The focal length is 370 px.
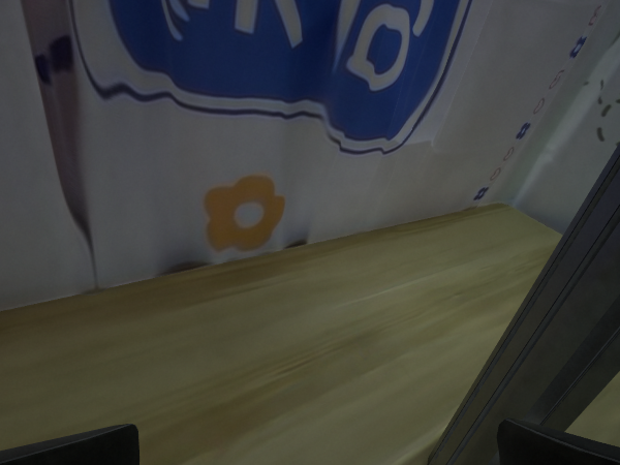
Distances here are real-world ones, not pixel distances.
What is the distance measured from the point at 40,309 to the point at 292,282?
0.26 m

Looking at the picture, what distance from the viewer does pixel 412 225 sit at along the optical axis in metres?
0.64

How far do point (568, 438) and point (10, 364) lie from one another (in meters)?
0.40

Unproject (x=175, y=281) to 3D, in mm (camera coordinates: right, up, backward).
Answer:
(-153, -56, -437)

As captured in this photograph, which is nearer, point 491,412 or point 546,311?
point 546,311

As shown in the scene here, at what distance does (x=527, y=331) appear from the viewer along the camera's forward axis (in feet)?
0.61

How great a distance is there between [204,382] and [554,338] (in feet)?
0.92

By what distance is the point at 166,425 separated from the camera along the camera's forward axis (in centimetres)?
29.9

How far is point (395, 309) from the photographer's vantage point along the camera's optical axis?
17.76 inches

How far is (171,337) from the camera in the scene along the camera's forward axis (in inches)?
14.59

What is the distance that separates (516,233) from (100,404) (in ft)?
2.23

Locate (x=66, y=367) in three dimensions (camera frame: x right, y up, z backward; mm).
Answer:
(-206, -115, -330)

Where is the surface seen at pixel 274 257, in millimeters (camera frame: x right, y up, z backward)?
(-46, -34, -503)

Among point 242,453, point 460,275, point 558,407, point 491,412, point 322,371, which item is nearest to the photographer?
point 558,407

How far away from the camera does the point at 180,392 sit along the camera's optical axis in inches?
12.76

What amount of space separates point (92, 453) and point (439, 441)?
28.8cm

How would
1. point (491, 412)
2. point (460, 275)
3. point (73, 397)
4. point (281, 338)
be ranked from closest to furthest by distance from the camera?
point (491, 412), point (73, 397), point (281, 338), point (460, 275)

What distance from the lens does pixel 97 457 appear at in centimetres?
6.6

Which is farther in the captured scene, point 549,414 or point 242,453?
point 242,453

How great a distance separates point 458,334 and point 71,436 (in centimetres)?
43.1

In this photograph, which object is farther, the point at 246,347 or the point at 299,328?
the point at 299,328

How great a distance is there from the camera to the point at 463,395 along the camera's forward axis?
0.36 metres

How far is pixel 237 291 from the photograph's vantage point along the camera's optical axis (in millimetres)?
437
